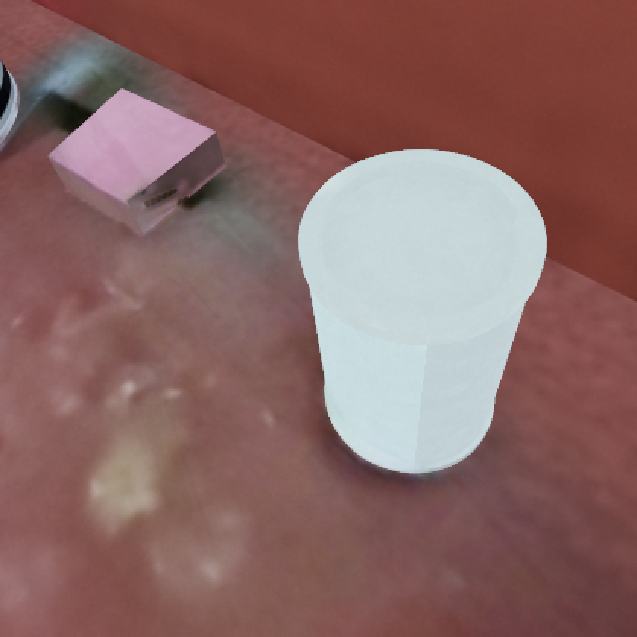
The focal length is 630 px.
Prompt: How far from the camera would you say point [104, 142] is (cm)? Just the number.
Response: 25.1

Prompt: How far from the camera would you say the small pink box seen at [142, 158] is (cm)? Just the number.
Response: 24.3

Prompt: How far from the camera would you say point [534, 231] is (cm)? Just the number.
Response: 13.4

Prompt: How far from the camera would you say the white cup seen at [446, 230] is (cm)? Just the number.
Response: 14.0

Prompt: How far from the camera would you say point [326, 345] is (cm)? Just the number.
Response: 15.6

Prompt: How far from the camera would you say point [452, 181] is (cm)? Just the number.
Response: 14.7

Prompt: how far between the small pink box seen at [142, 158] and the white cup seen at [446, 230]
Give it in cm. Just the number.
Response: 14.9

